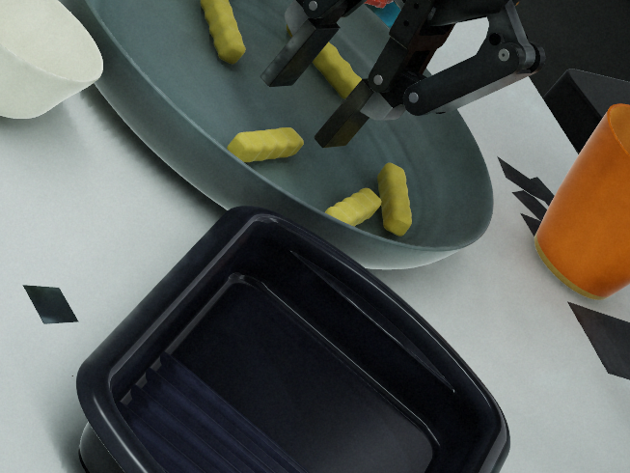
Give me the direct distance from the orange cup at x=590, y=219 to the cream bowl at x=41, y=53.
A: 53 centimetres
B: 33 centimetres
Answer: B
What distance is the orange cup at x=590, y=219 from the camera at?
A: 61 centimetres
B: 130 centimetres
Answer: B
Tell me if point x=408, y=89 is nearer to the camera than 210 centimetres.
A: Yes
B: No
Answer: A
